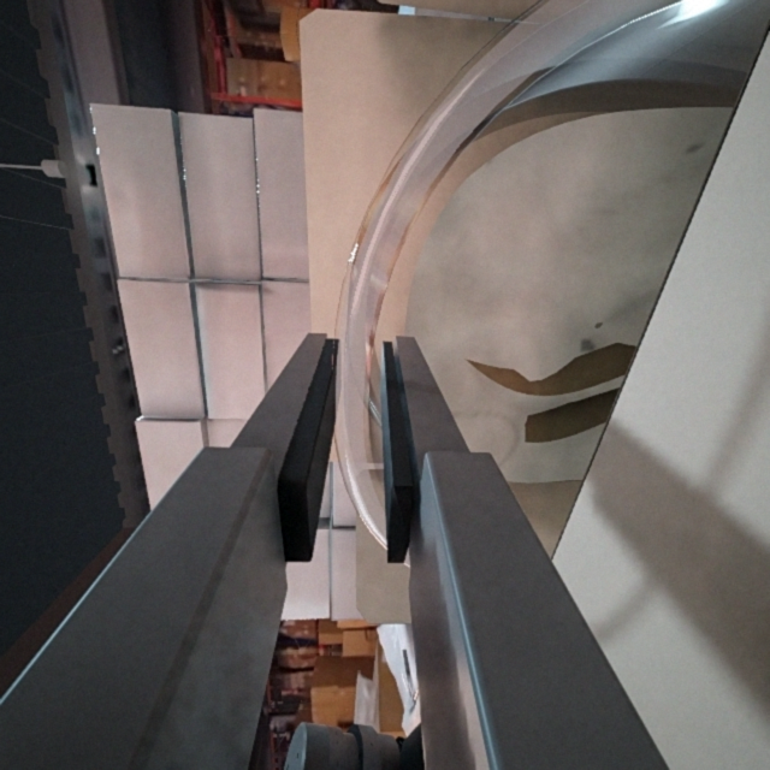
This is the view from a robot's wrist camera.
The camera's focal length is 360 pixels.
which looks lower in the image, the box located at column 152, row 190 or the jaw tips the jaw tips
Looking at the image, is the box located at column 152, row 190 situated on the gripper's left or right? left
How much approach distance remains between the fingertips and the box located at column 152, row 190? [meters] 0.295 m
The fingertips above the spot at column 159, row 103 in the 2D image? no
